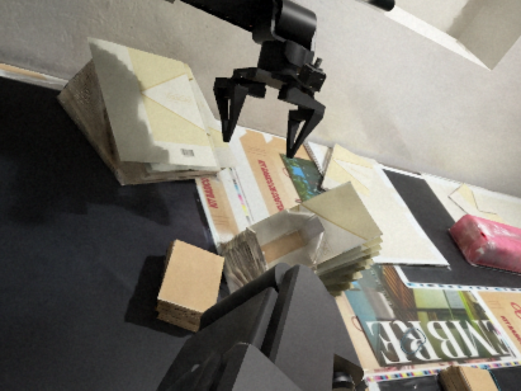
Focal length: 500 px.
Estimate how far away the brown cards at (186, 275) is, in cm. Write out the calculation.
Real size ≈ 7.0 cm
Endpoints: (166, 269), (219, 286)
Size in the image = sqrt((219 - 166)^2 + (286 - 269)^2) = 56 px
Depth = focal length * real size / size in the image = 500 * 7.0 / 56 = 62.5 cm
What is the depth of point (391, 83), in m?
1.168
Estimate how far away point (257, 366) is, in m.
0.154
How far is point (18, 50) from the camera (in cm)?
80.5
